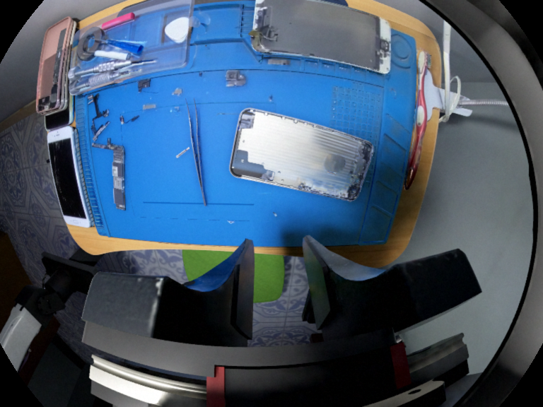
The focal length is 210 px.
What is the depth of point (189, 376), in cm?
76.5
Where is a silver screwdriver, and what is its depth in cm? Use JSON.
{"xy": [102, 76], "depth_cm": 15.2}
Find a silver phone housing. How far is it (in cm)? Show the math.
Location: (322, 149)
Edges: (294, 189), (308, 121)
Size in pixels = sqrt((308 - 294)^2 + (189 - 121)^2) = 69 px
True size: about 7.8 cm
Distance from the camera = focal length * true size / size in pixels = 210 * 7.8 / 69 = 23.7 cm
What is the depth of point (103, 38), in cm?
13.8
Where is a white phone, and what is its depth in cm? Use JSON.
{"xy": [66, 166], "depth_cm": 19.6}
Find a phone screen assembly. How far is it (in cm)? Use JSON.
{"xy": [289, 26], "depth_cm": 15.8}
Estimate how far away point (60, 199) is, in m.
0.216
